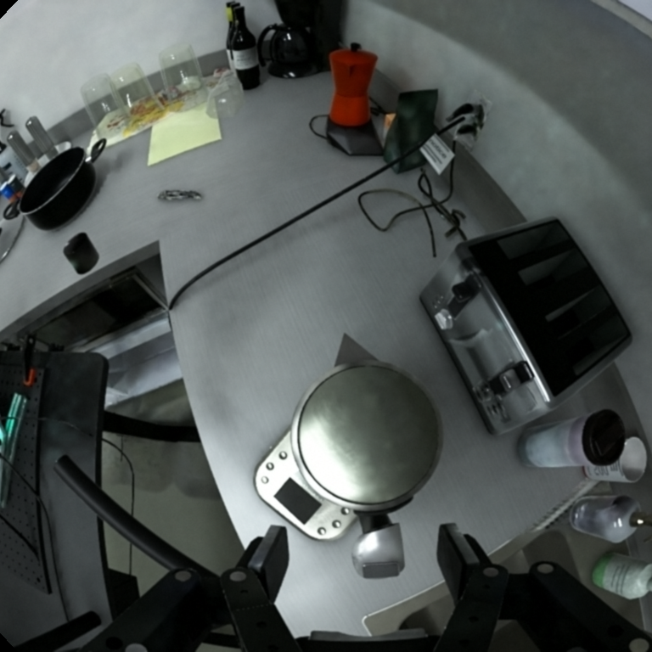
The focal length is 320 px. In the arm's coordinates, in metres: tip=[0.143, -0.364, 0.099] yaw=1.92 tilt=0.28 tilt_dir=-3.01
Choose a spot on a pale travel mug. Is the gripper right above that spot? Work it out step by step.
Pale travel mug: at (560, 447)
Spot straight below the gripper: (353, 507)
Gap right in the image: about 0.279 m
Gap up in the image: about 0.023 m
Image right, in the arm's axes = (cos(yaw), sin(yaw)) = (cos(1.92), sin(1.92)) = (-0.342, 0.940)
Image up, in the arm's axes = (-sin(yaw), cos(yaw)) = (-0.940, -0.342)
Move = gap right * image right + gap up * image up = 0.279 * (-0.342, 0.940) + 0.023 * (-0.940, -0.342) = (-0.117, 0.254) m
Target = tip + move = (0.143, -0.364) + (-0.117, 0.254) = (0.026, -0.110) m
Distance to move = sqrt((-0.117)^2 + 0.254^2) = 0.280 m
Lined up (within 0.02 m)? 0.280 >= 0.02, so no
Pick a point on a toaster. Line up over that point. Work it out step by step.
Toaster: at (548, 301)
Spot straight below the gripper: (353, 507)
Gap right in the image: about 0.249 m
Gap up in the image: about 0.204 m
Image right, in the arm's axes = (cos(yaw), sin(yaw)) = (cos(1.92), sin(1.92)) = (-0.342, 0.940)
Image up, in the arm's axes = (-sin(yaw), cos(yaw)) = (-0.940, -0.342)
Move = gap right * image right + gap up * image up = 0.249 * (-0.342, 0.940) + 0.204 * (-0.940, -0.342) = (-0.277, 0.164) m
Target = tip + move = (0.143, -0.364) + (-0.277, 0.164) = (-0.134, -0.200) m
Distance to move = sqrt((-0.277)^2 + 0.164^2) = 0.322 m
Lined up to begin with (within 0.02 m)? 0.322 >= 0.02, so no
